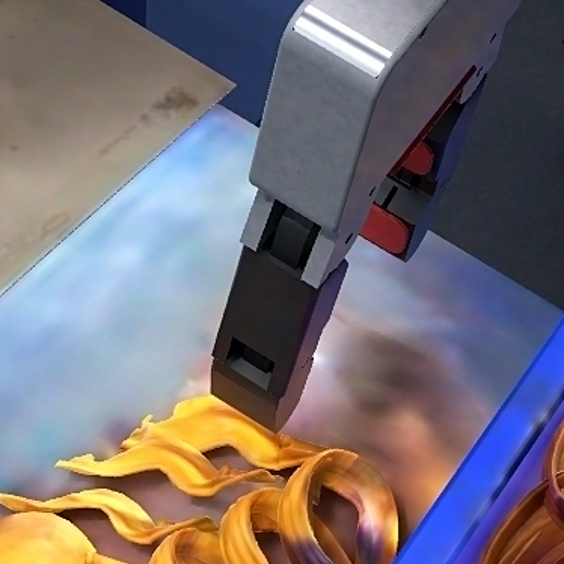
Calculate the distance from the spot at pixel (545, 288) to the spot at pixel (418, 20). I need it in centimeters. Roughly is fine. Tell me briefly.
Answer:
About 84 cm.
Calculate the distance from the spot at pixel (133, 537) to the spot at pixel (389, 548). I need it in centimeters. Roughly is fine. Tell me briefly.
Answer:
About 13 cm.
Calculate the distance from the spot at pixel (82, 468) to the spot at pixel (18, 151). I need it in centimeters. Roughly is fine. Tell me briefly.
Answer:
About 24 cm.
camera to the spot at pixel (418, 20) distance pls
I need it in centimeters. Roughly is fine. Tell me briefly.
Answer:
Estimated at 90 cm.
Distance of the spot at pixel (82, 468) from the lens, in centimeters? Roughly is fine. Tell me briefly.
Answer:
Looks like 117 cm.
Need the closer of the spot at pixel (389, 548) and the spot at pixel (18, 151) to the camera. Tell me briefly.
Answer:
The spot at pixel (389, 548) sits closer.
Compute the depth of the spot at pixel (343, 226) in camera coordinates. I need it in centimeters. Roughly is fine. Tell me briefly.
Answer:
97 cm, roughly.
Give me the depth of the spot at pixel (133, 537). I need it in centimeters. Roughly is fine. Tell me briefly.
Answer:
Its depth is about 115 cm.
